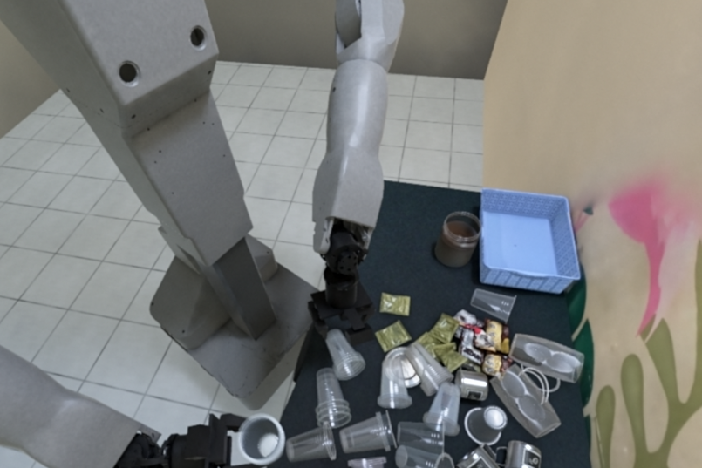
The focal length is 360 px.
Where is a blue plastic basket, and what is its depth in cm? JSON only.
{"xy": [513, 227], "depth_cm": 100.3}
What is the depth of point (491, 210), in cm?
103.5
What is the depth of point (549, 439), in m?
0.704
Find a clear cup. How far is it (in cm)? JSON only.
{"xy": [393, 385], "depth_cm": 72.7}
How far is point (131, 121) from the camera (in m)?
0.549
